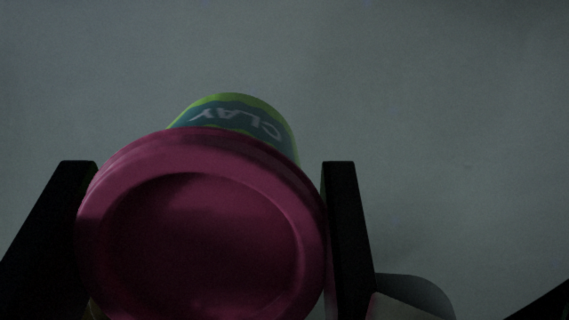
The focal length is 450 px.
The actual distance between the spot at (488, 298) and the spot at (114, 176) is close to 31.3 cm.
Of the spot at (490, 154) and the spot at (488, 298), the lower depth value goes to the spot at (490, 154).
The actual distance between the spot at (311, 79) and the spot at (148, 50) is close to 9.0 cm.
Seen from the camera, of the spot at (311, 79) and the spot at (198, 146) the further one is the spot at (311, 79).
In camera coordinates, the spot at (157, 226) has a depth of 9.0 cm.
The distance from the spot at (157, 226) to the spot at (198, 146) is 2.2 cm.
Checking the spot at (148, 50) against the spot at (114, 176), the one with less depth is the spot at (114, 176).
